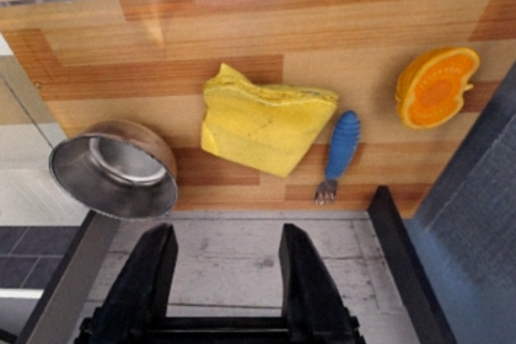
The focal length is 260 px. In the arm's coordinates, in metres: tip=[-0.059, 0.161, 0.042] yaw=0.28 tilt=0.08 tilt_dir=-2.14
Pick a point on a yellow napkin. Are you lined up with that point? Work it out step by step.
Yellow napkin: pixel (238, 109)
Where the gripper would land: (238, 107)
Error right in the picture ~ 0.001 m
Error up in the picture ~ -0.005 m
Picture right, in the arm's axes = (cos(yaw), sin(yaw)) = (cos(0.28), sin(0.28)) = (0.961, 0.276)
Picture up, in the arm's axes = (-sin(yaw), cos(yaw)) = (-0.276, 0.961)
Move = error right * picture right + error up * picture up = 0.001 * (0.961, 0.276) + (-0.005) * (-0.276, 0.961) = (0.002, -0.005) m
Target = tip + move = (-0.059, 0.161) + (0.002, -0.005) = (-0.057, 0.156) m
Length of the move = sqrt(0.002**2 + (-0.005)**2) = 0.005 m
Lined up (within 0.02 m)? 0.005 < 0.02, so yes
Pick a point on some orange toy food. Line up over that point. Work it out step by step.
Orange toy food: pixel (440, 75)
Where the gripper would land: (238, 107)
Error right in the picture ~ 0.138 m
Error up in the picture ~ 0.036 m
Picture right, in the arm's axes = (cos(yaw), sin(yaw)) = (cos(0.28), sin(0.28)) = (0.961, 0.276)
Picture up, in the arm's axes = (-sin(yaw), cos(yaw)) = (-0.276, 0.961)
Move = error right * picture right + error up * picture up = 0.138 * (0.961, 0.276) + 0.036 * (-0.276, 0.961) = (0.123, 0.073) m
Target = tip + move = (-0.059, 0.161) + (0.123, 0.073) = (0.064, 0.234) m
Length of the move = sqrt(0.123**2 + 0.073**2) = 0.143 m
Lined up before moving (within 0.02 m)? 0.143 >= 0.02, so no
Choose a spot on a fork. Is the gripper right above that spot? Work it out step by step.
Fork: pixel (350, 124)
Where the gripper would land: (238, 107)
Error right in the picture ~ 0.101 m
Error up in the picture ~ -0.019 m
Picture right, in the arm's axes = (cos(yaw), sin(yaw)) = (cos(0.28), sin(0.28)) = (0.961, 0.276)
Picture up, in the arm's axes = (-sin(yaw), cos(yaw)) = (-0.276, 0.961)
Move = error right * picture right + error up * picture up = 0.101 * (0.961, 0.276) + (-0.019) * (-0.276, 0.961) = (0.102, 0.010) m
Target = tip + move = (-0.059, 0.161) + (0.102, 0.010) = (0.043, 0.171) m
Length of the move = sqrt(0.102**2 + 0.010**2) = 0.102 m
Lined up (within 0.02 m)? 0.102 >= 0.02, so no
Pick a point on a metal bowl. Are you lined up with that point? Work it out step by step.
Metal bowl: pixel (102, 179)
Where the gripper would land: (238, 107)
Error right in the picture ~ -0.155 m
Error up in the picture ~ -0.106 m
Picture right, in the arm's axes = (cos(yaw), sin(yaw)) = (cos(0.28), sin(0.28)) = (0.961, 0.276)
Picture up, in the arm's axes = (-sin(yaw), cos(yaw)) = (-0.276, 0.961)
Move = error right * picture right + error up * picture up = -0.155 * (0.961, 0.276) + (-0.106) * (-0.276, 0.961) = (-0.120, -0.145) m
Target = tip + move = (-0.059, 0.161) + (-0.120, -0.145) = (-0.179, 0.016) m
Length of the move = sqrt((-0.120)**2 + (-0.145)**2) = 0.188 m
Lined up (within 0.02 m)? 0.188 >= 0.02, so no
